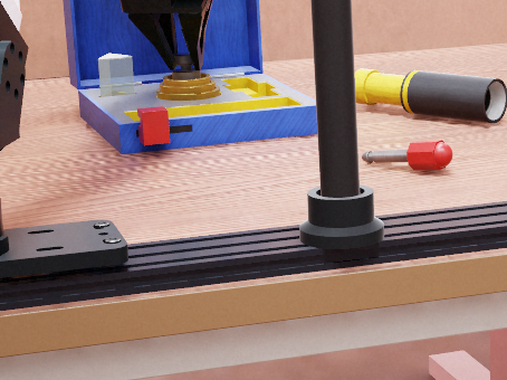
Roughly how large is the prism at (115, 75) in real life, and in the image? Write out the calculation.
Actual span ≈ 3.8 cm
Edge pixels: (114, 53), (117, 96)
Span in pixels = √((117 − 114)² + (96 − 53)²) = 43 px
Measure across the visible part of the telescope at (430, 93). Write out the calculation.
Actual span ≈ 4.0 cm
Edge pixels: (428, 115), (433, 71)
Span in pixels = √((433 − 428)² + (115 − 71)²) = 44 px
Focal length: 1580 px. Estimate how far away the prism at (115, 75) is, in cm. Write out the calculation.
Depth = focal length × actual span ÷ span in pixels = 1580 × 3.8 ÷ 43 = 139.6 cm
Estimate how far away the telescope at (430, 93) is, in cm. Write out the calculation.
Depth = focal length × actual span ÷ span in pixels = 1580 × 4.0 ÷ 44 = 143.6 cm
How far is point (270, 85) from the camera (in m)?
1.479
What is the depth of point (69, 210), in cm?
114.7
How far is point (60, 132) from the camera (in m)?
1.418
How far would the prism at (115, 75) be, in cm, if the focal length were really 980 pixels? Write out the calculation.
Depth = focal length × actual span ÷ span in pixels = 980 × 3.8 ÷ 43 = 86.6 cm
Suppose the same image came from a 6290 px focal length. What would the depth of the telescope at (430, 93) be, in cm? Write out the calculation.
Depth = focal length × actual span ÷ span in pixels = 6290 × 4.0 ÷ 44 = 571.8 cm
